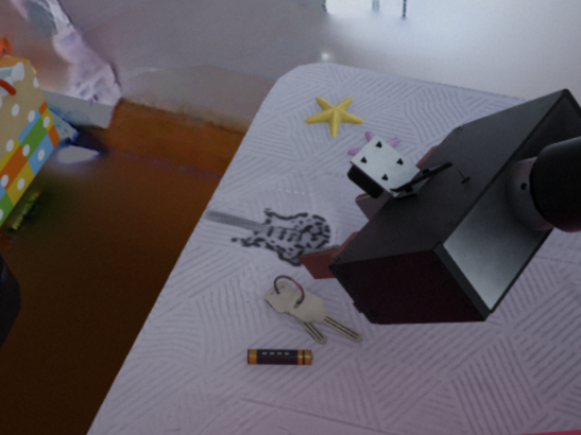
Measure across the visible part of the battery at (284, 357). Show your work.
Actual size ≈ 4.4 cm
Opposite edges: (247, 357), (313, 357)
Size in the image = 313 - 247 = 66 px
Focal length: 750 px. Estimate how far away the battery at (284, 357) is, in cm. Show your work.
Distance from the camera = focal length × actual size / size in the image = 750 × 4.4 / 66 = 50.0 cm
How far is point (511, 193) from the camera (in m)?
0.364
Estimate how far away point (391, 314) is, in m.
0.399
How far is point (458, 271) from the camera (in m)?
0.344
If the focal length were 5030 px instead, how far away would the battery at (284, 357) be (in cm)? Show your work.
Distance from the camera = focal length × actual size / size in the image = 5030 × 4.4 / 66 = 335.3 cm
